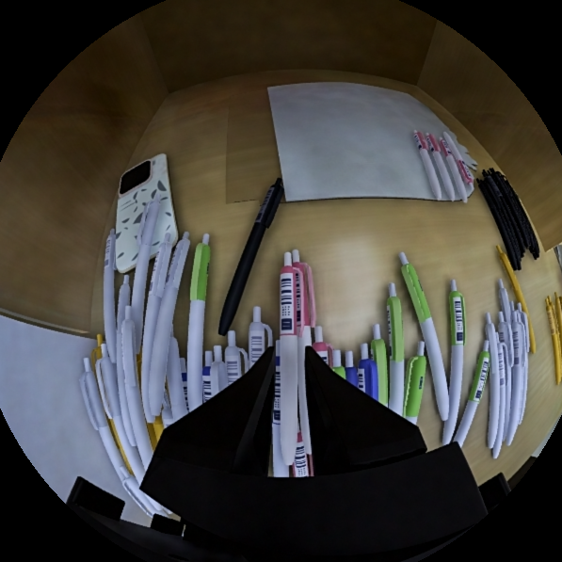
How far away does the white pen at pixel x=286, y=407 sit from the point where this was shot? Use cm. Roughly 11.0 centimetres.
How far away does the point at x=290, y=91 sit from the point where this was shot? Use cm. Roughly 26.1 centimetres.
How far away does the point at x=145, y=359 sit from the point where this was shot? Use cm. Roughly 11.2 centimetres.
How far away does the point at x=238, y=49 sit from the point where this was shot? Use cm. Roughly 25.7 centimetres.
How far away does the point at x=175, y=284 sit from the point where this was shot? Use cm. Roughly 13.6 centimetres.
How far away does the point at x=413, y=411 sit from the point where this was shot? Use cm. Roughly 11.0 centimetres.
